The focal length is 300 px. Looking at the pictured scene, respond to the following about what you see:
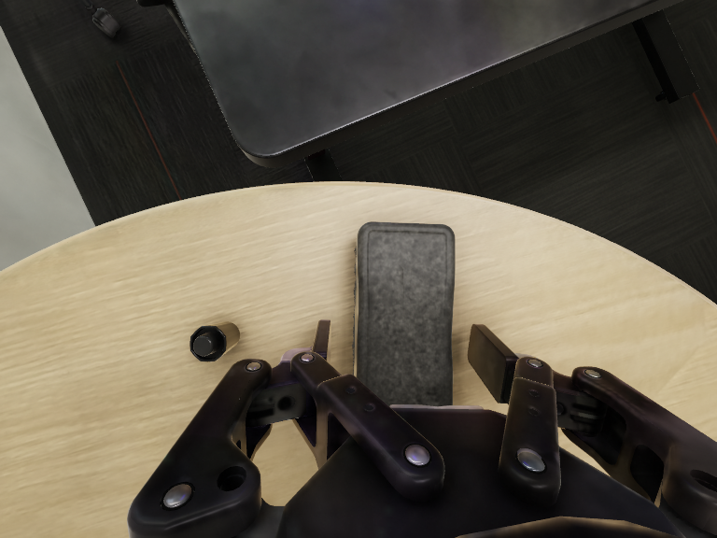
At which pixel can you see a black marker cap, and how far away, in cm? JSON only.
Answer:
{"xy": [215, 342], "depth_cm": 14.6}

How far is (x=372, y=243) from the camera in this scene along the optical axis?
0.15 meters

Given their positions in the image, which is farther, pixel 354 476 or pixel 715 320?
pixel 715 320

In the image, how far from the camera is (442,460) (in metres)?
0.07

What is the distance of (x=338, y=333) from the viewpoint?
174 millimetres

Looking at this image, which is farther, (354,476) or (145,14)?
(145,14)

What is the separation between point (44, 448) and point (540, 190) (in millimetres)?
1077

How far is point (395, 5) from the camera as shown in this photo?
0.17 metres

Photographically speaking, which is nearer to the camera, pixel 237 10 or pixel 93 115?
pixel 237 10

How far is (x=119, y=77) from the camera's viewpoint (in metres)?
0.85

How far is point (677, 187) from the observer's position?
36.02 inches

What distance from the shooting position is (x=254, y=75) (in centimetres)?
16.5

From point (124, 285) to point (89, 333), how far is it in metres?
0.03

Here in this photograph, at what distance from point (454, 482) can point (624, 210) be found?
3.828 ft

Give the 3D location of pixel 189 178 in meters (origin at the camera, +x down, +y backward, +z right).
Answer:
(-0.257, -0.854, -0.480)

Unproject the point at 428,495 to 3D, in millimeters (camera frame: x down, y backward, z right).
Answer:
(46, -62, 14)

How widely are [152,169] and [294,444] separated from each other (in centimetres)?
95.3

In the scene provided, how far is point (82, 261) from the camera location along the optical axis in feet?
0.56
